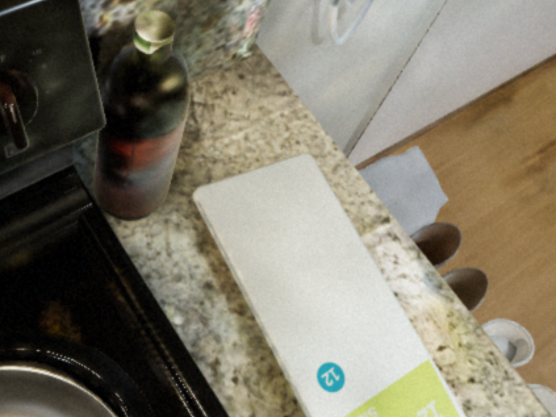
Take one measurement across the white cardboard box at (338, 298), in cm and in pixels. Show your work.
Real size ≈ 12.5 cm
Edges: (266, 341), (381, 273)
Size in pixels = √((381 − 266)² + (341 − 273)²) = 134 px
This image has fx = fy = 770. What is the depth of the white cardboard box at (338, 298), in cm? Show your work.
Depth = focal length × real size ÷ size in pixels = 770 × 12.5 ÷ 134 = 71.8 cm
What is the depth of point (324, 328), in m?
0.680
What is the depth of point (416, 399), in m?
0.665
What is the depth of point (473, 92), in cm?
197.5
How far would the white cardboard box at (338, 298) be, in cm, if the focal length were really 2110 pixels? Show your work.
Depth = focal length × real size ÷ size in pixels = 2110 × 12.5 ÷ 134 = 196.8 cm
